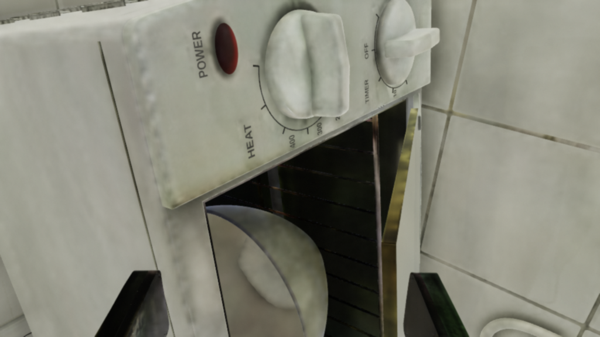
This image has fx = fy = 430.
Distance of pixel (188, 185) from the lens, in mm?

Around 125 mm.

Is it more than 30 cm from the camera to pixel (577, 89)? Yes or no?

No.

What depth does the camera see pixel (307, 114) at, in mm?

Around 156 mm.

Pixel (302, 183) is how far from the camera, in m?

Around 0.312 m.

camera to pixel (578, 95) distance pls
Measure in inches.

Around 8.9 in.

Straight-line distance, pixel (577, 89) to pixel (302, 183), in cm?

Around 17.7 cm.

